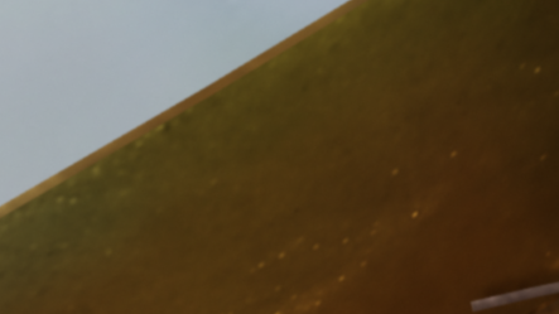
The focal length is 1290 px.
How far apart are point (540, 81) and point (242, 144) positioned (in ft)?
0.39

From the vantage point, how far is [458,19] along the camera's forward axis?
392 mm

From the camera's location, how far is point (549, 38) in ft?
1.39

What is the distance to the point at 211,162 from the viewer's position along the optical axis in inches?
14.54

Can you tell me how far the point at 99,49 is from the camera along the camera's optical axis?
0.70 metres

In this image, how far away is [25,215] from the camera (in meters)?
0.34

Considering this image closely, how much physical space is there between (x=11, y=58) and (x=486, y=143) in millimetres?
356

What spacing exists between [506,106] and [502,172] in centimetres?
3.1

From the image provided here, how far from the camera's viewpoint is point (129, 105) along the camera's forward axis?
66.6 cm

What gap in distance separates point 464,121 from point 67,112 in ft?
0.99

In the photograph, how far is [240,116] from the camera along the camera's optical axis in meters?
0.36

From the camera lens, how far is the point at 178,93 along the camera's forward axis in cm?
66.4

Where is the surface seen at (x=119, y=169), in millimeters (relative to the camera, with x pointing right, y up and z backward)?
(-44, -3, -352)

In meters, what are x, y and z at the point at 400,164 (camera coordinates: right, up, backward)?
(0.039, -0.002, -0.419)

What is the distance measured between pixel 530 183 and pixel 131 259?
0.16 m

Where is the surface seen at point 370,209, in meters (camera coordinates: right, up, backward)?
(0.030, -0.017, -0.424)

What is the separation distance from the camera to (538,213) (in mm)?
482
